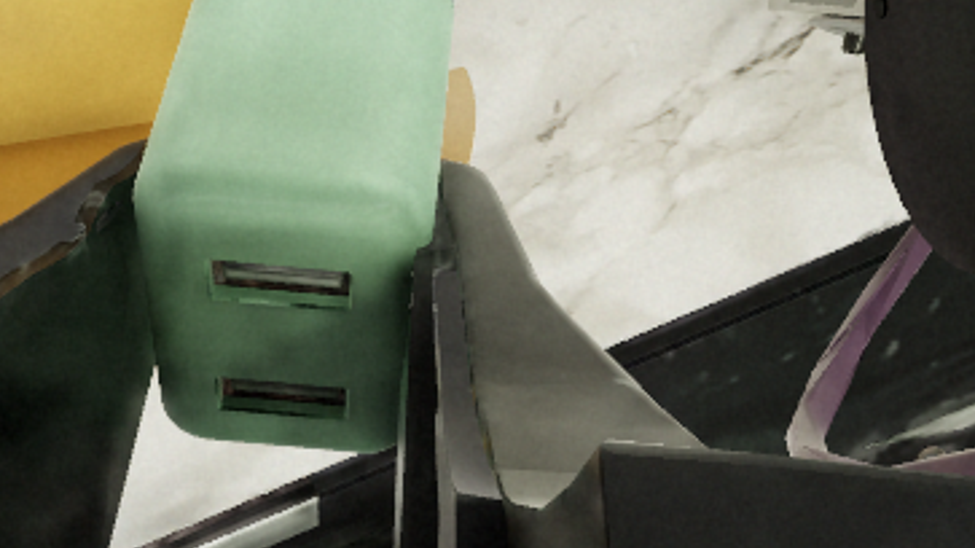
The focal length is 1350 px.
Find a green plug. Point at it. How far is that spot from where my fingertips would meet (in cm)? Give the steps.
Where the fingertips would meet: at (317, 146), depth ≈ 14.5 cm
Green plug: at (251, 186), depth ≈ 11.5 cm
Forward = object depth - fingertip depth = 11.5 - 14.5 = -3.0 cm
Right of the fingertips ≈ -0.2 cm
Down from the fingertips ≈ 0.3 cm
Distance = sqrt(forward^2 + right^2 + down^2) = sqrt((-3.0)^2 + (-0.2)^2 + 0.3^2) = 3.0 cm
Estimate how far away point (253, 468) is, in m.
0.45
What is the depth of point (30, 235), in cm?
10.9
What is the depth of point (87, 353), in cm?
11.3
